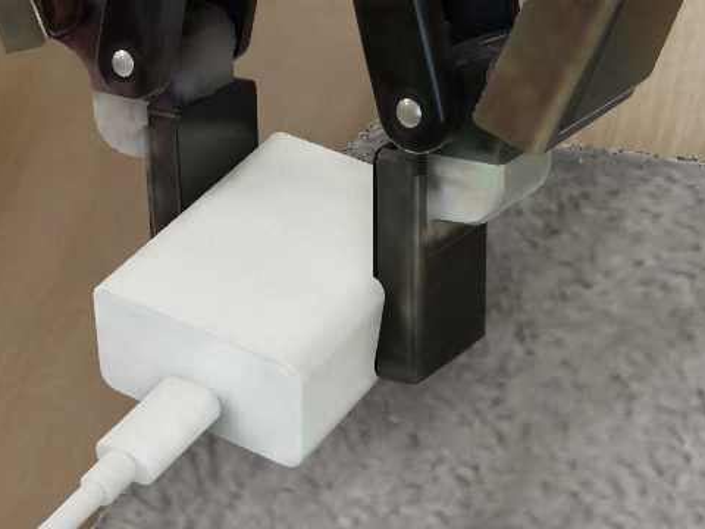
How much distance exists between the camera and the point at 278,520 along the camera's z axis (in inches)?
13.19

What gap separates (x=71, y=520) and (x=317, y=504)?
0.07 m

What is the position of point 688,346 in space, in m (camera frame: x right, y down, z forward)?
(0.053, 0.013, 0.322)

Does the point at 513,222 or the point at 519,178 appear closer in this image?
the point at 519,178

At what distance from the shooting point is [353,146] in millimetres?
387

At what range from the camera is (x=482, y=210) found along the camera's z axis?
29.0 cm

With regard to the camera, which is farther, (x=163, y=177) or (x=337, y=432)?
(x=337, y=432)

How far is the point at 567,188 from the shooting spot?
36.4 centimetres

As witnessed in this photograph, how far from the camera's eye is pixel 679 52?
41.6 cm

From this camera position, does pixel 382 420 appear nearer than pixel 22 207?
Yes

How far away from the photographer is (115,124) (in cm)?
32.2

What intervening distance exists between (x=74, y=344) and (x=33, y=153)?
0.210 feet

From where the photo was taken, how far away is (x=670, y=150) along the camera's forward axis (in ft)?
1.30

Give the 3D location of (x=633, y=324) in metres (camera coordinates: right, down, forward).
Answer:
(0.046, 0.010, 0.330)

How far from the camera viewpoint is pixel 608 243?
1.152 ft

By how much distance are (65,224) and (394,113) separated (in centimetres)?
15.3
